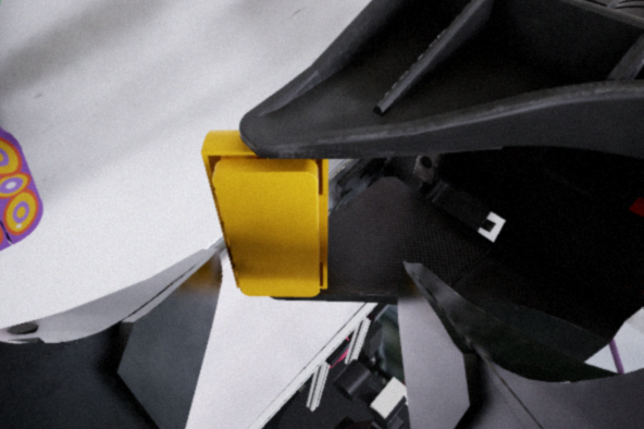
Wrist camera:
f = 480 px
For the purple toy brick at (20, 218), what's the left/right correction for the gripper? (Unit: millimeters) left by 132
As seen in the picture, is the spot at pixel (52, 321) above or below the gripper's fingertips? below
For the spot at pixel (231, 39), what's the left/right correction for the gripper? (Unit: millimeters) left by 58
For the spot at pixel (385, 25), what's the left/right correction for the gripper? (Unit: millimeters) right by 18
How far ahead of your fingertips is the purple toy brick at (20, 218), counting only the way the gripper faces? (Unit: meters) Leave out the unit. 0.047
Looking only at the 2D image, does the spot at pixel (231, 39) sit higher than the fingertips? yes
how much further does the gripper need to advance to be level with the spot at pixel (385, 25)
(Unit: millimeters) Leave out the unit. 47
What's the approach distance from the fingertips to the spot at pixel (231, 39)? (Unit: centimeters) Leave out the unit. 19.1
